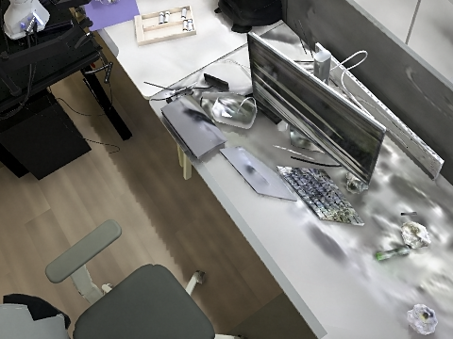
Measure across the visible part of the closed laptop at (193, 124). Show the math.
Physical size ~ 15.0 cm
Opposite edges: (179, 135), (207, 114)
Apparent size = sqrt((207 - 179)**2 + (135 - 114)**2) = 35 px
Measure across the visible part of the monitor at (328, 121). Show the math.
Physical size ~ 59.7 cm
Opposite edges: (266, 41), (371, 177)
Apparent size = sqrt((371 - 266)**2 + (177 - 41)**2) = 172 px
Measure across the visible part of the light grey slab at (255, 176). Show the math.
Physical size ~ 10.9 cm
Opposite edges: (248, 184), (267, 166)
Apparent size = sqrt((267 - 248)**2 + (184 - 166)**2) = 26 px
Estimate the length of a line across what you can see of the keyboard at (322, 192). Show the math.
Physical size ~ 13.7 cm
Opposite edges: (307, 206), (334, 183)
Apparent size = sqrt((334 - 307)**2 + (206 - 183)**2) = 35 px
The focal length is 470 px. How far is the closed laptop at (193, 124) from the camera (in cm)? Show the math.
Distance from the camera = focal length * physical size / apparent size = 470 * 15.0 / 35 = 201.4 cm
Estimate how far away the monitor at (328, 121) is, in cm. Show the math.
Distance from the camera = focal length * physical size / apparent size = 470 * 59.7 / 172 = 163.1 cm
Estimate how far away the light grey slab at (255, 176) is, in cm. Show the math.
Distance from the camera = focal length * physical size / apparent size = 470 * 10.9 / 26 = 197.0 cm
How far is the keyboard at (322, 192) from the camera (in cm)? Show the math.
Distance from the camera = focal length * physical size / apparent size = 470 * 13.7 / 35 = 184.0 cm
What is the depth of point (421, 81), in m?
1.652
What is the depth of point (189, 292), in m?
2.279
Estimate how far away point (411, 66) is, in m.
1.656
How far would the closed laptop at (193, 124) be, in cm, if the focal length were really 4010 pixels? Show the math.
Distance from the camera = focal length * physical size / apparent size = 4010 * 15.0 / 35 = 1718.6 cm
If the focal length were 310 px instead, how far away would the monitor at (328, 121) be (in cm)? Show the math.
Distance from the camera = focal length * physical size / apparent size = 310 * 59.7 / 172 = 107.6 cm
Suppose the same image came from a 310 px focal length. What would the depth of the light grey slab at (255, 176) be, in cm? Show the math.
Distance from the camera = focal length * physical size / apparent size = 310 * 10.9 / 26 = 130.0 cm
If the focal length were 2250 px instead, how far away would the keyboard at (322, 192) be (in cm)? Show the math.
Distance from the camera = focal length * physical size / apparent size = 2250 * 13.7 / 35 = 880.7 cm
